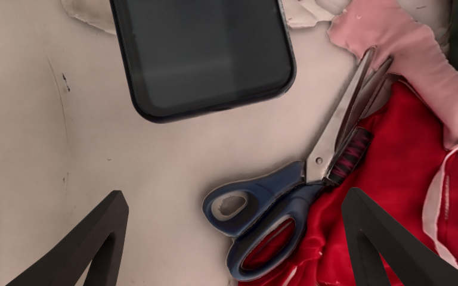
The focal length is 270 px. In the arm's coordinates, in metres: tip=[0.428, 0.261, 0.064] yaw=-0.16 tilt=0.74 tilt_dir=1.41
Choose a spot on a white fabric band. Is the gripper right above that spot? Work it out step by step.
White fabric band: at (429, 221)
Spot straight below the gripper: (229, 162)
Gap right in the picture ≈ 0.152 m
Gap up in the picture ≈ -0.040 m
Picture right, in the arm's axes = (cos(yaw), sin(yaw)) = (cos(-0.16), sin(-0.16)) = (0.987, -0.159)
Picture up, in the arm's axes = (-sin(yaw), cos(yaw)) = (0.159, 0.987)
Move = gap right * picture right + gap up * picture up = 0.152 * (0.987, -0.159) + (-0.040) * (0.159, 0.987) = (0.144, -0.064) m
Goal = tip + move = (0.428, 0.261) + (0.144, -0.064) = (0.572, 0.197) m
Length of the move = sqrt(0.144^2 + (-0.064)^2) = 0.158 m
Lined up (within 0.02 m)? 0.158 >= 0.02, so no
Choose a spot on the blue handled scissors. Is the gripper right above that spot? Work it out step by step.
Blue handled scissors: at (279, 211)
Spot straight below the gripper: (229, 162)
Gap right in the picture ≈ 0.045 m
Gap up in the picture ≈ -0.043 m
Picture right, in the arm's axes = (cos(yaw), sin(yaw)) = (cos(-0.16), sin(-0.16)) = (0.987, -0.159)
Picture up, in the arm's axes = (-sin(yaw), cos(yaw)) = (0.159, 0.987)
Move = gap right * picture right + gap up * picture up = 0.045 * (0.987, -0.159) + (-0.043) * (0.159, 0.987) = (0.038, -0.050) m
Goal = tip + move = (0.428, 0.261) + (0.038, -0.050) = (0.466, 0.211) m
Length of the move = sqrt(0.038^2 + (-0.050)^2) = 0.063 m
Lined up (within 0.02 m)? 0.063 >= 0.02, so no
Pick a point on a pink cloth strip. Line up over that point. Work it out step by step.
Pink cloth strip: at (408, 58)
Spot straight below the gripper: (229, 162)
Gap right in the picture ≈ 0.155 m
Gap up in the picture ≈ 0.093 m
Picture right, in the arm's axes = (cos(yaw), sin(yaw)) = (cos(-0.16), sin(-0.16)) = (0.987, -0.159)
Picture up, in the arm's axes = (-sin(yaw), cos(yaw)) = (0.159, 0.987)
Move = gap right * picture right + gap up * picture up = 0.155 * (0.987, -0.159) + 0.093 * (0.159, 0.987) = (0.168, 0.067) m
Goal = tip + move = (0.428, 0.261) + (0.168, 0.067) = (0.596, 0.328) m
Length of the move = sqrt(0.168^2 + 0.067^2) = 0.181 m
Lined up already (within 0.02 m)? 0.181 >= 0.02, so no
